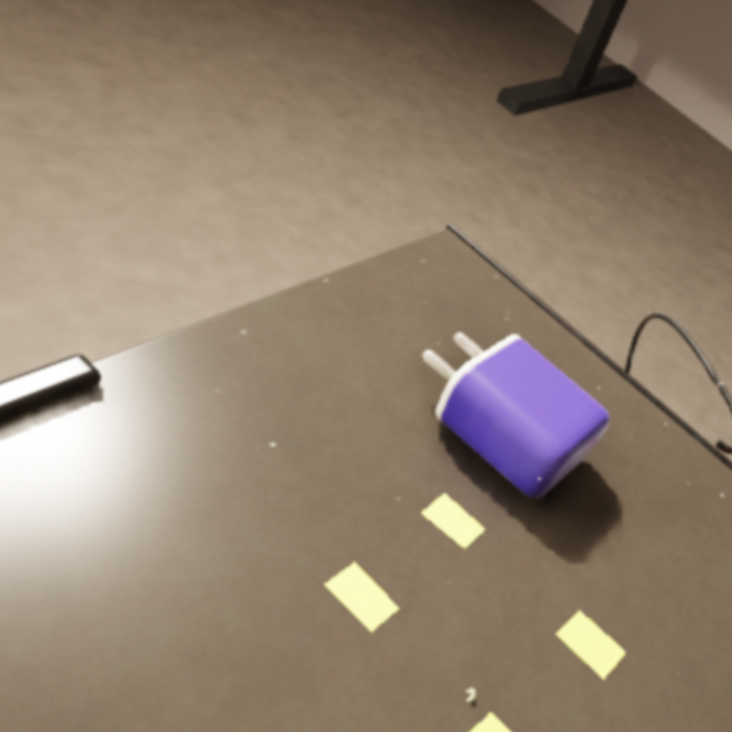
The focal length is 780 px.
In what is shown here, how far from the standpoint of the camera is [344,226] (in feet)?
5.374

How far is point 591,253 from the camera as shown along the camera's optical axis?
1814 millimetres

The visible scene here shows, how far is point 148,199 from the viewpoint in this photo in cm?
154.3

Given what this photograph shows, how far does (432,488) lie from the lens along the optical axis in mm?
268

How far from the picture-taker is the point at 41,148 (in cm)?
156.7

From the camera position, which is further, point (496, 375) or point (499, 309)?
point (499, 309)

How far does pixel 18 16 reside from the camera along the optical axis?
1.848m

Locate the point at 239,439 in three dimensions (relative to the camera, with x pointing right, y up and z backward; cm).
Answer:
(-3.9, -2.5, -26.5)

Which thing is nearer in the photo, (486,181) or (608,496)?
(608,496)

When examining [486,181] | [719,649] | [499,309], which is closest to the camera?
[719,649]

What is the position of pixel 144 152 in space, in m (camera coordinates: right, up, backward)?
(-0.391, 0.382, -1.637)

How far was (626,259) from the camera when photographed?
183.8cm

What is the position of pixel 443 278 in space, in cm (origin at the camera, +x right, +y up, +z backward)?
(3.6, 3.7, -35.3)

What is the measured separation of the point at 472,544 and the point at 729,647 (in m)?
0.098

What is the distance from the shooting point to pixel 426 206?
5.788 ft

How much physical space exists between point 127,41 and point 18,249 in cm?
72.2

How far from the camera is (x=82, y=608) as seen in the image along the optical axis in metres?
0.214

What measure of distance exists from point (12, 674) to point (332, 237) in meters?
1.438

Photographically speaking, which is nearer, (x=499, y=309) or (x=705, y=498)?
(x=705, y=498)

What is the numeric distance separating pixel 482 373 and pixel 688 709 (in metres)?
0.131

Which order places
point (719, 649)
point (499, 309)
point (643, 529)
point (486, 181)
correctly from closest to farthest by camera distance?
1. point (719, 649)
2. point (643, 529)
3. point (499, 309)
4. point (486, 181)

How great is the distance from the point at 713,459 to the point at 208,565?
210mm

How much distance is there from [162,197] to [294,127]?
0.414 m
